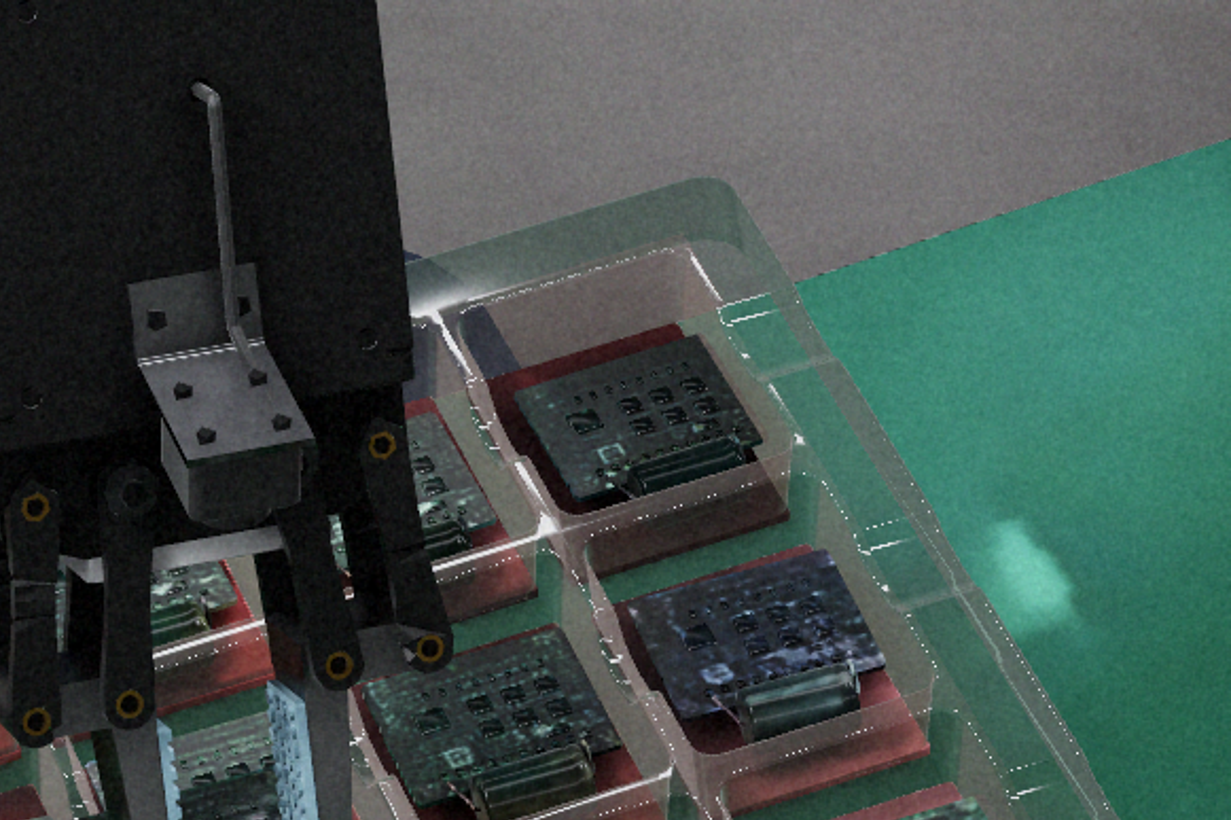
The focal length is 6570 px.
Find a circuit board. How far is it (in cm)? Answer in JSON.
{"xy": [638, 441], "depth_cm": 162.5}
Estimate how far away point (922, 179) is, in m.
2.76
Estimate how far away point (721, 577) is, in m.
1.59
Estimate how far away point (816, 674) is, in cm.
155.4
